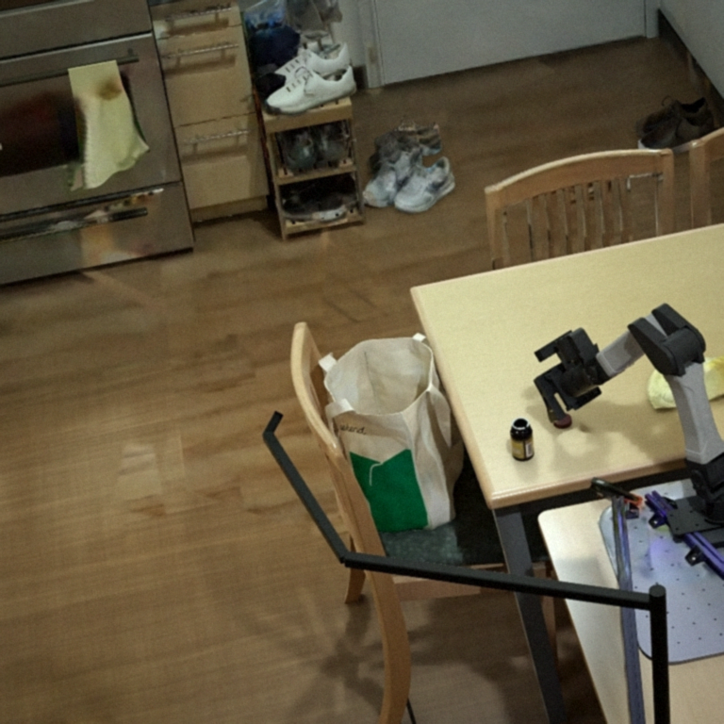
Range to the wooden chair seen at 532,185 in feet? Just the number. 16.6
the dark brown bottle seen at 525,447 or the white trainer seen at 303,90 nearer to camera dark brown bottle
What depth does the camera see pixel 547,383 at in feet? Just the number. 14.4
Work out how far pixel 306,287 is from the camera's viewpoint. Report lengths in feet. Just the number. 20.5
